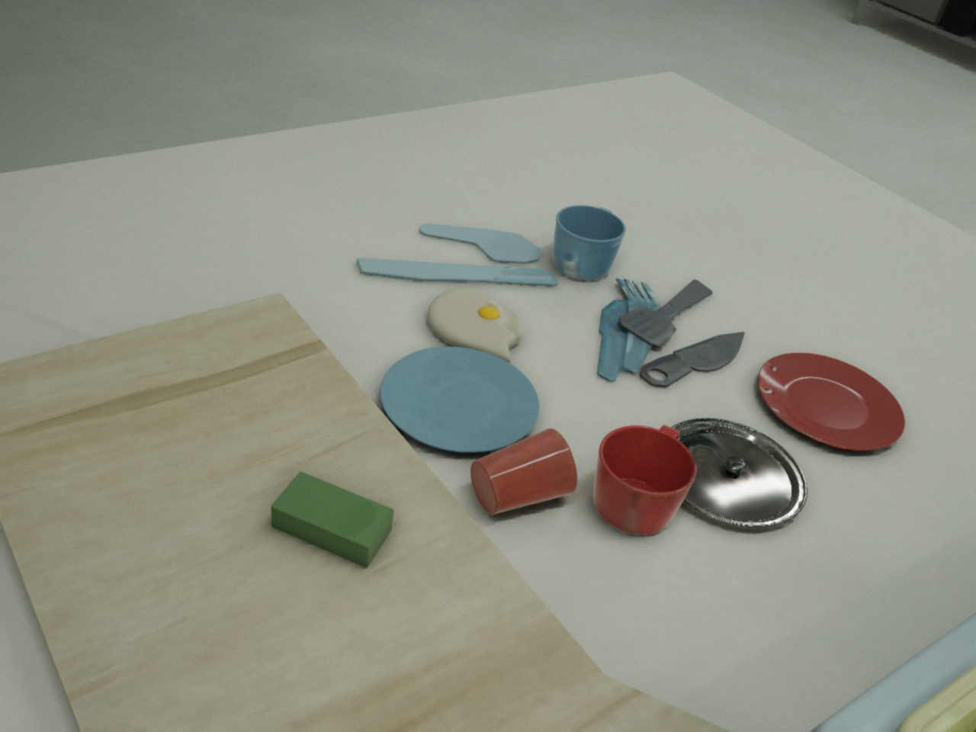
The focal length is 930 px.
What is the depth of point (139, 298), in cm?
65.6
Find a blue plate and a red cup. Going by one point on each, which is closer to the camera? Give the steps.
Blue plate: at (481, 401), depth ≈ 61.5 cm
Red cup: at (499, 478), depth ≈ 52.1 cm
Compare the depths: 52.1 < 61.5
Closer to the camera: red cup
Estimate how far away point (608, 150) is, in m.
0.960
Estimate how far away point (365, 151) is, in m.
0.883
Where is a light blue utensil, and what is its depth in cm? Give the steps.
Position in the image: (489, 245)
Edges: (424, 235), (541, 252)
Apparent size = sqrt((541 - 424)^2 + (252 - 235)^2) = 118 px
True size ≈ 9.9 cm
Depth = focal length * true size / apparent size = 930 * 9.9 / 118 = 78.0 cm
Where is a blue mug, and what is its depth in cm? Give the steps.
Position in the image: (577, 226)
Edges: (553, 239), (619, 246)
Apparent size = sqrt((619 - 553)^2 + (246 - 239)^2) = 66 px
True size ≈ 5.3 cm
Depth = focal length * true size / apparent size = 930 * 5.3 / 66 = 74.7 cm
